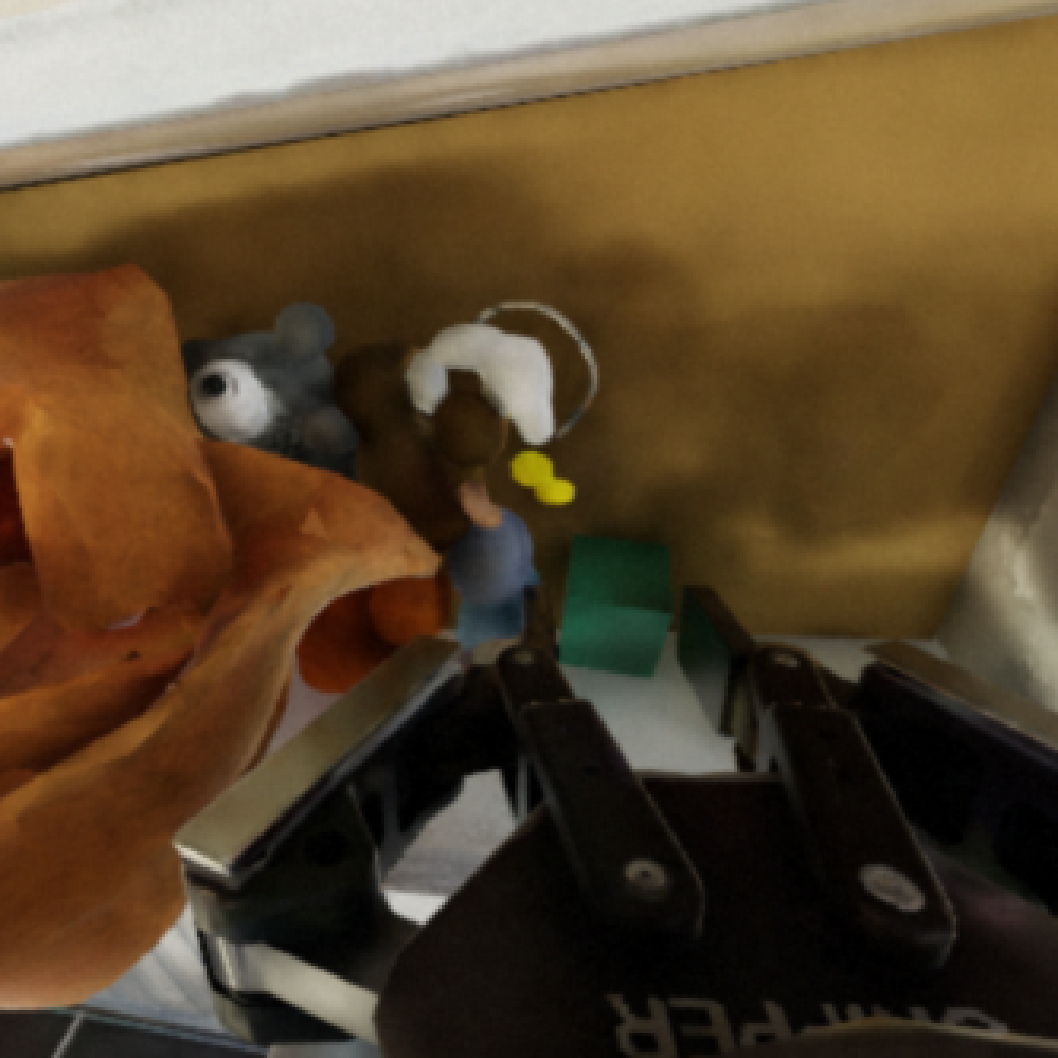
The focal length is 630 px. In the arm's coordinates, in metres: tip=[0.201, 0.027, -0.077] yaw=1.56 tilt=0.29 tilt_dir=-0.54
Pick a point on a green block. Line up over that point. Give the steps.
Green block: at (627, 586)
Where the gripper would land: (612, 594)
Gap right in the image: about 0.004 m
Gap up in the image: about 0.001 m
Image right, in the arm's axes = (cos(yaw), sin(yaw)) = (cos(1.56), sin(1.56)) = (0.011, 1.000)
Image up, in the arm's axes = (-sin(yaw), cos(yaw)) = (-1.000, 0.011)
Move = gap right * image right + gap up * image up = 0.004 * (0.011, 1.000) + 0.001 * (-1.000, 0.011) = (-0.001, 0.004) m
New position = tip + move = (0.201, 0.027) + (-0.001, 0.004) = (0.200, 0.031) m
Distance to move = sqrt((-0.001)^2 + 0.004^2) = 0.004 m
Lined up already (within 0.02 m)? 0.004 < 0.02, so yes
